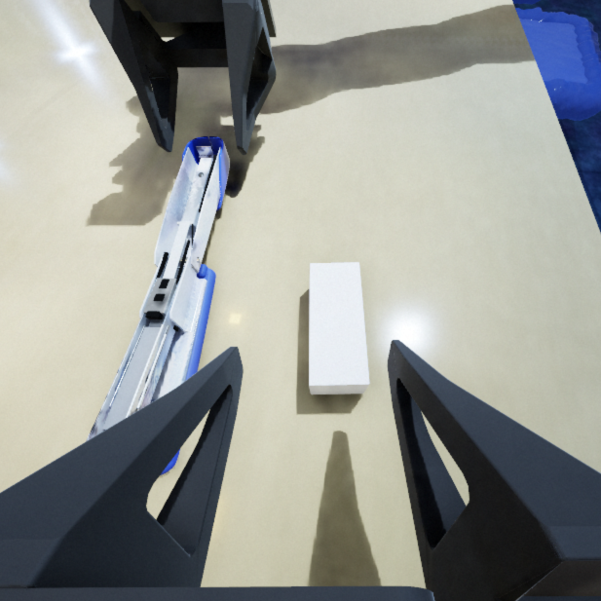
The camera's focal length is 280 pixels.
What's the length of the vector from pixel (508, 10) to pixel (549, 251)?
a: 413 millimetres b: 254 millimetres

a

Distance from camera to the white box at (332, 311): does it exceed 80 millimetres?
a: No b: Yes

b

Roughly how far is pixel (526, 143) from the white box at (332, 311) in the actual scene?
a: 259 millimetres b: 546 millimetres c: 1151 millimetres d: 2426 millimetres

a

